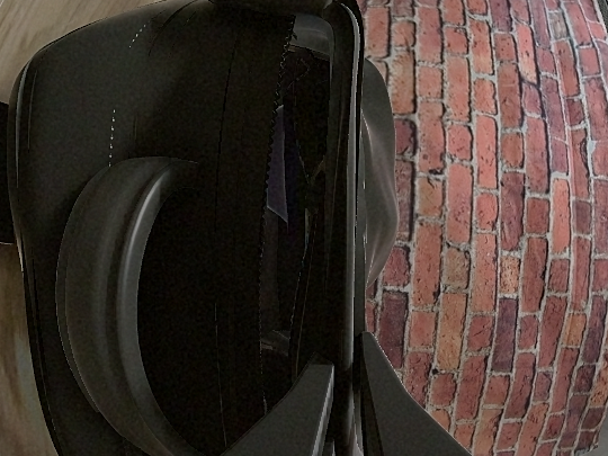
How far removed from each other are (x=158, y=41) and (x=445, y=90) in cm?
80.9

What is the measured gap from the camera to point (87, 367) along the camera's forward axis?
75 millimetres

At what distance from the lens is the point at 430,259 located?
73.3 centimetres

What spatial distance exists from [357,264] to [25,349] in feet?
0.525

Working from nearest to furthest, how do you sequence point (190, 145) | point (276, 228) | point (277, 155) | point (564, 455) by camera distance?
point (190, 145), point (277, 155), point (276, 228), point (564, 455)

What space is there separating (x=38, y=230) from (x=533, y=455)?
3.654ft

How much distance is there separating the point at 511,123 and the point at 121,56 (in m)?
0.872

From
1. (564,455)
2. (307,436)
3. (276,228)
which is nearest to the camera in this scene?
(307,436)

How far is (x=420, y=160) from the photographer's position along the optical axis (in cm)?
74.8

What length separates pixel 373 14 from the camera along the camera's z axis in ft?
2.669

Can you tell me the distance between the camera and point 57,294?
76 millimetres

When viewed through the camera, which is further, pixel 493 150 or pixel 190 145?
pixel 493 150

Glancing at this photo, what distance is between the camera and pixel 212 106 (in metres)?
0.099

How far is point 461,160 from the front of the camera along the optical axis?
73.2 cm

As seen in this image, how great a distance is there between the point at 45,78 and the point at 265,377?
0.254 metres

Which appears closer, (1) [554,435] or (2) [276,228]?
(2) [276,228]

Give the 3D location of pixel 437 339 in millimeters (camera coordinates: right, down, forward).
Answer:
(300, 258, 726)

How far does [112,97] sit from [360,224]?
0.083 meters

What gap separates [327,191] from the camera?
0.075m

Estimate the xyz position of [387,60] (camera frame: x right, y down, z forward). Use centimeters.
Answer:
(20.1, -42.4, 78.7)

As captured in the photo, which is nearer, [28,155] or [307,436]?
[307,436]

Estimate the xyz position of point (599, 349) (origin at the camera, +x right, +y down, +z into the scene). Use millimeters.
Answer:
(761, 326, 632)

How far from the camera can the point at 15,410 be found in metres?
0.109
